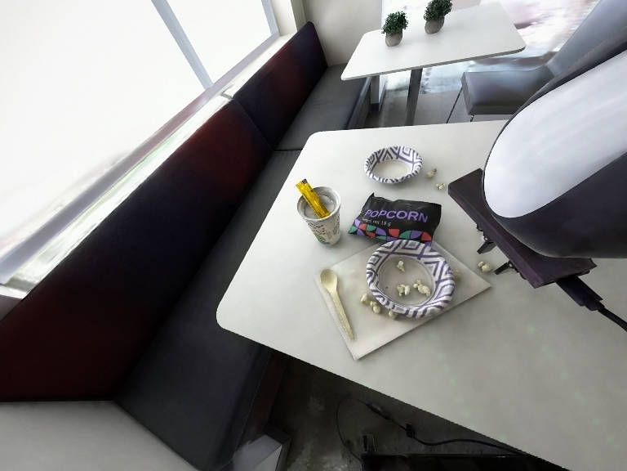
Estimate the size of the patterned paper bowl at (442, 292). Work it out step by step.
True size ~ 14.8 cm
Opposite edges: (383, 305), (437, 251)
Apparent size = sqrt((437 - 383)**2 + (305 - 251)**2) = 76 px
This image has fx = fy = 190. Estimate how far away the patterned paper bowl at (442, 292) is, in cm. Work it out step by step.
Distance = focal length * true size / apparent size = 190 * 14.8 / 76 = 37.0 cm
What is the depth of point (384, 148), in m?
0.578
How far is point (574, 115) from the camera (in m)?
0.080
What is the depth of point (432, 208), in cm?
41.3
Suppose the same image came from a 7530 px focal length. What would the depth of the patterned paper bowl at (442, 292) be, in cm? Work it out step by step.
Distance = focal length * true size / apparent size = 7530 * 14.8 / 76 = 1466.4 cm
